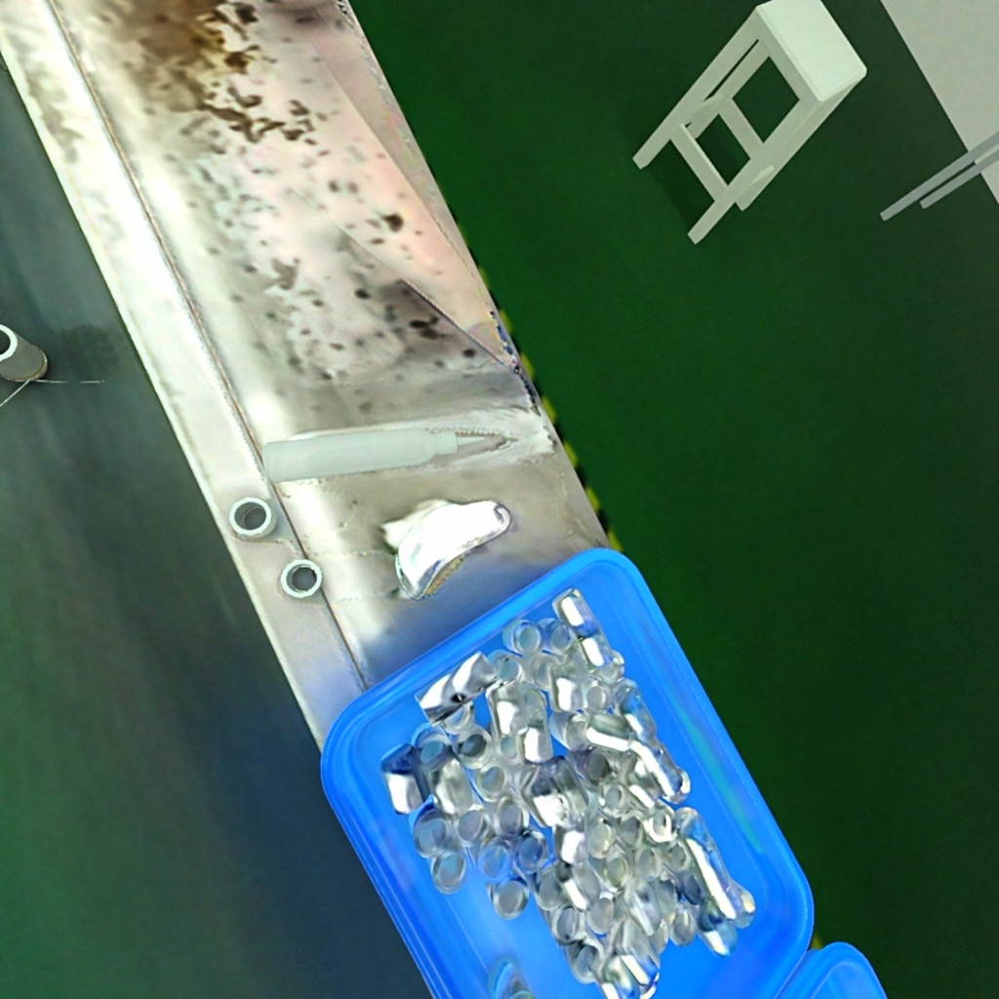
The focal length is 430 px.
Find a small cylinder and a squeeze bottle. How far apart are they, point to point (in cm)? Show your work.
Small cylinder: at (264, 528), depth ~ 28.4 cm
Squeeze bottle: at (338, 450), depth ~ 30.6 cm
Difference across the image ~ 6.7 cm
Depth difference = 30.6 - 28.4 = 2.2 cm
Straight-line distance = sqrt(difference across the image**2 + depth difference**2) = sqrt(6.7**2 + 2.2**2) = 7.1 cm
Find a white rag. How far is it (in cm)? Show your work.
Location: (443, 533)
Edges: (399, 576), (491, 502)
Size in pixels = sqrt((491 - 399)**2 + (576 - 502)**2) = 118 px
Actual size ~ 9.5 cm
Depth = focal length * actual size / size in pixels = 430 * 9.5 / 118 = 34.6 cm
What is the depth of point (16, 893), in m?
0.243
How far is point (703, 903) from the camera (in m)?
0.324
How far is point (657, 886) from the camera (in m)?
0.314
